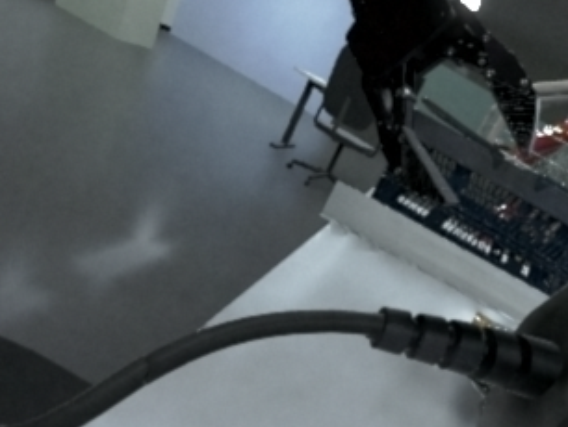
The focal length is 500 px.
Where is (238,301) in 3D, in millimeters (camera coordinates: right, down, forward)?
(-25, 56, 315)

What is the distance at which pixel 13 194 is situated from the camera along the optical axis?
1997mm

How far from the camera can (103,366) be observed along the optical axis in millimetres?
1327

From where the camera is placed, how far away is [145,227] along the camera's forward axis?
2182 millimetres

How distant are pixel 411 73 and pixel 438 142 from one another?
0.643 ft

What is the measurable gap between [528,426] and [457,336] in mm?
24

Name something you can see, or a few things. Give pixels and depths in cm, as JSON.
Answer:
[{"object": "white divider strip", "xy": [370, 221], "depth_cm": 57.0}]

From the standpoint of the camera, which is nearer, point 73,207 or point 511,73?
point 511,73

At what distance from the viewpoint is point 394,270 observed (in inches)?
20.31

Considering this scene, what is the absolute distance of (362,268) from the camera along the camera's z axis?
0.476 metres

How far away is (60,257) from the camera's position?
172.9 centimetres

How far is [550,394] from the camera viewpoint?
7.8 cm

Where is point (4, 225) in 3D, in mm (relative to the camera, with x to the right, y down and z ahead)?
(-841, 60, 1777)

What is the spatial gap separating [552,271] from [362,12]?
1.266 ft

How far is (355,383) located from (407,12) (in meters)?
0.277

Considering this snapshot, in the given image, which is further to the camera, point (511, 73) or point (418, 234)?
point (418, 234)

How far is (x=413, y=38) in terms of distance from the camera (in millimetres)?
381
